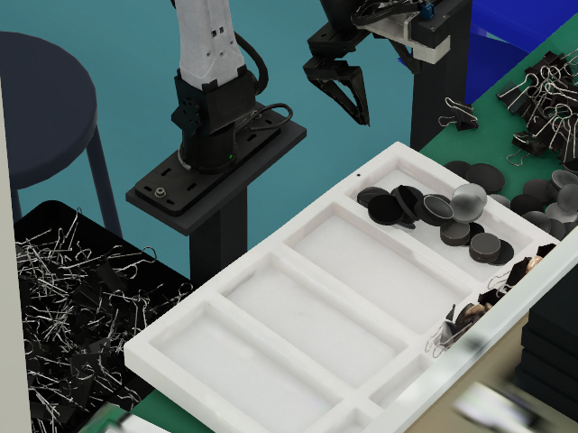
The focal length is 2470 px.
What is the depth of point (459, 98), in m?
3.340
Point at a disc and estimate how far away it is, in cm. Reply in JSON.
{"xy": [470, 204], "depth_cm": 283.9}
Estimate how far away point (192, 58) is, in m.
2.801
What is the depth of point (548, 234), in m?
2.848
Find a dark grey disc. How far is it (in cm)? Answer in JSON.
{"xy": [480, 241], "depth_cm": 281.3}
